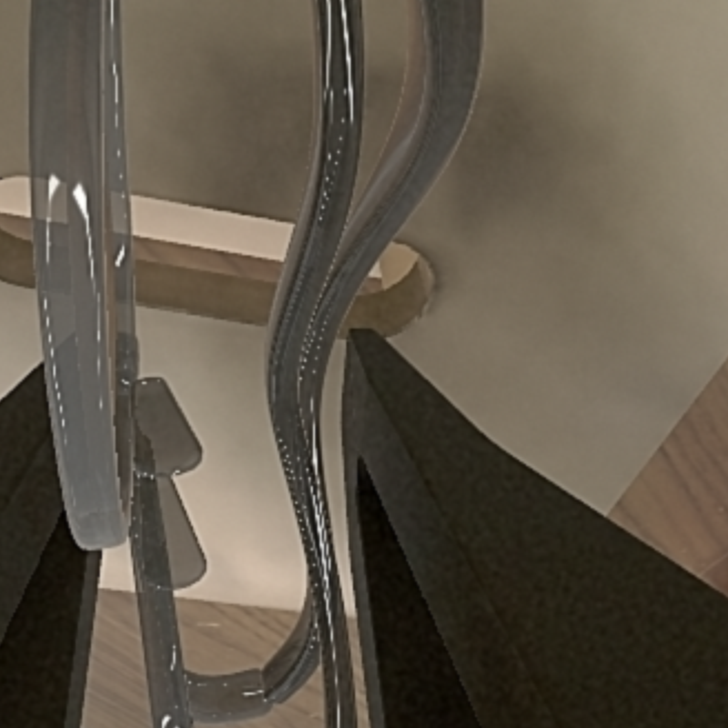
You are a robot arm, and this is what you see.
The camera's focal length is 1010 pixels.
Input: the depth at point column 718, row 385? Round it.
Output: 30 cm.
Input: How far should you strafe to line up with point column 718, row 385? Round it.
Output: 15 cm to the right.
